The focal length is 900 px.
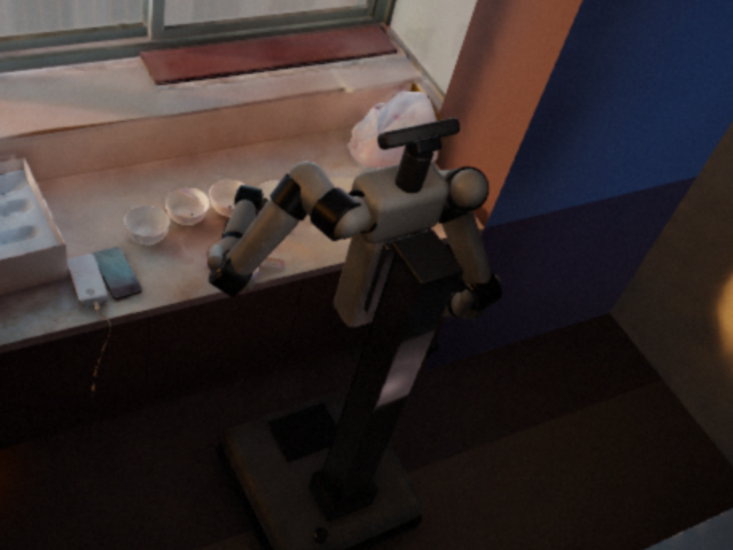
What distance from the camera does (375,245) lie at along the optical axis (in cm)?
192.4

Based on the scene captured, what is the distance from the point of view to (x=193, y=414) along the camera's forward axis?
2.932 m

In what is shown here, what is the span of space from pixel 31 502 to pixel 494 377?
5.353 feet

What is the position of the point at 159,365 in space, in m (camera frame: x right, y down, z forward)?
(-0.632, 0.278, 2.737)

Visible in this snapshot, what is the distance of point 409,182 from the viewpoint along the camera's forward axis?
6.045 ft

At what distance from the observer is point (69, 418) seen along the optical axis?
272.4 centimetres

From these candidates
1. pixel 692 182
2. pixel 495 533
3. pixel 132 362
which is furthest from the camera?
pixel 692 182

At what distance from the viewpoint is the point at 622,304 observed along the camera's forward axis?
356.5 cm

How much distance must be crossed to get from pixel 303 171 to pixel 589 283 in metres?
1.790

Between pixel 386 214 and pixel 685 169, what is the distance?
1.576m

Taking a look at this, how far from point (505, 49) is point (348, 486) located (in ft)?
4.143

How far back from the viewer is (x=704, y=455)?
128.14 inches

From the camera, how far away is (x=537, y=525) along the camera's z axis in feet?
9.590

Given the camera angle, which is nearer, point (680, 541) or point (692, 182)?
point (680, 541)

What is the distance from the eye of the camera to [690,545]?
243.7 centimetres

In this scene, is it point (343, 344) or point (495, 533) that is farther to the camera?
point (343, 344)

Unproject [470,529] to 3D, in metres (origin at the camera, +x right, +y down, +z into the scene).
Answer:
(0.330, 0.811, 2.861)
